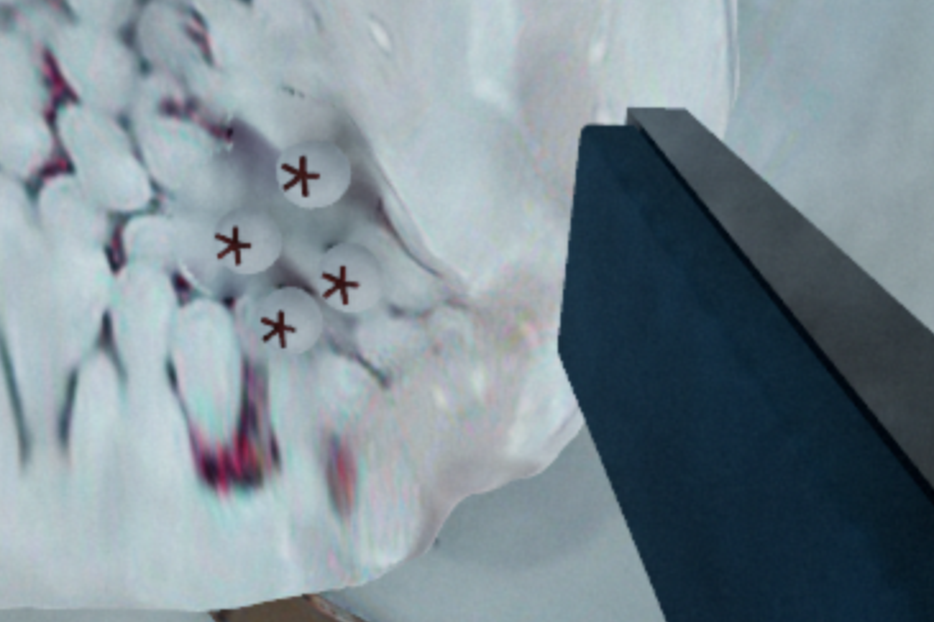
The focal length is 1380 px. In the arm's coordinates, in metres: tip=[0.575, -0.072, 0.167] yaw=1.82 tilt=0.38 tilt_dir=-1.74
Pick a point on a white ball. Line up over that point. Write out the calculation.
White ball: at (344, 262)
Going straight down, the gripper lands at: (610, 37)
Error right in the picture ~ -0.051 m
Error up in the picture ~ -0.049 m
Picture right, in the arm's axes = (cos(yaw), sin(yaw)) = (cos(1.82), sin(1.82)) = (-0.247, 0.969)
Picture up, in the arm's axes = (-sin(yaw), cos(yaw)) = (-0.969, -0.247)
Move = error right * picture right + error up * picture up = -0.051 * (-0.247, 0.969) + (-0.049) * (-0.969, -0.247) = (0.060, -0.037) m
New position = tip + move = (0.575, -0.072) + (0.060, -0.037) = (0.635, -0.109) m
Length of the move = sqrt(0.060**2 + (-0.037)**2) = 0.070 m
Lined up already (within 0.02 m)? 0.070 >= 0.02, so no
